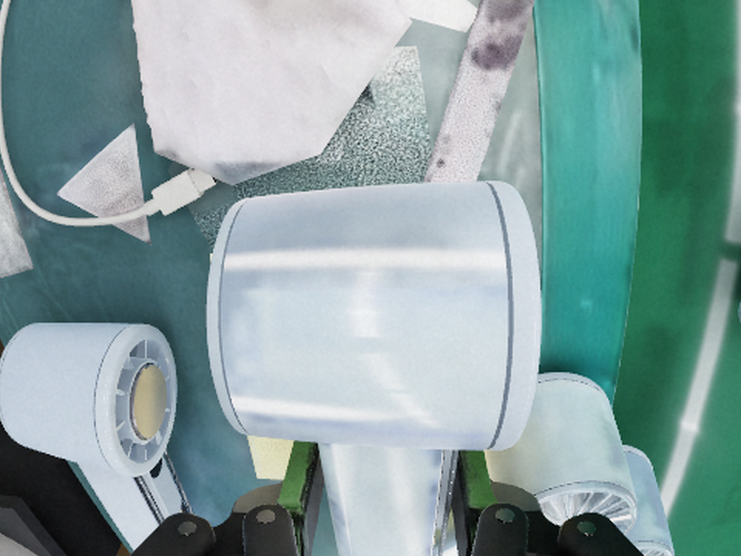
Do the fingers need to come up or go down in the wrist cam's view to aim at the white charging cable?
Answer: up
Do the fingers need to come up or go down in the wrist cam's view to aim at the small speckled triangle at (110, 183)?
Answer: up
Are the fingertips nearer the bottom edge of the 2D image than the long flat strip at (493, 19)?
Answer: yes
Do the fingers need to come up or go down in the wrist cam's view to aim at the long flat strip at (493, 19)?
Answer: up
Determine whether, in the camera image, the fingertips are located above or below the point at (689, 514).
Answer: above
